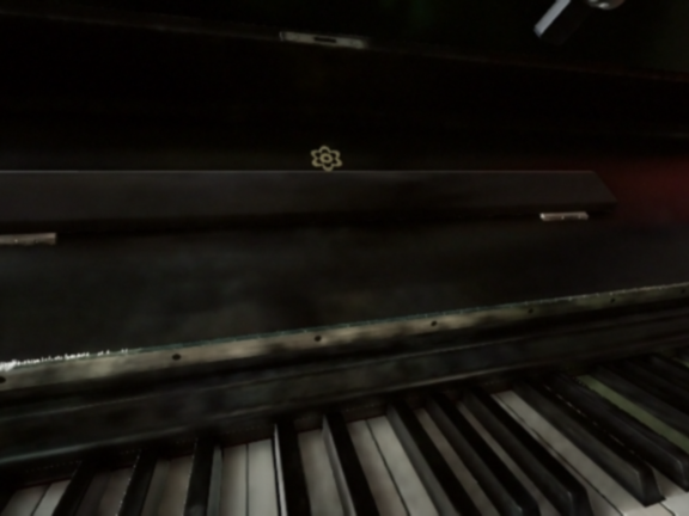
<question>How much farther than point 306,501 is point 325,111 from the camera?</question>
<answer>It's 119 millimetres farther away.</answer>
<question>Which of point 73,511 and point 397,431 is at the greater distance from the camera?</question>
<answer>Point 397,431 is farther.</answer>
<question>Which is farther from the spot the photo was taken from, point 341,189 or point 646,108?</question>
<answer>Point 646,108.</answer>
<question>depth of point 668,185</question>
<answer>I'd estimate 328 millimetres.</answer>
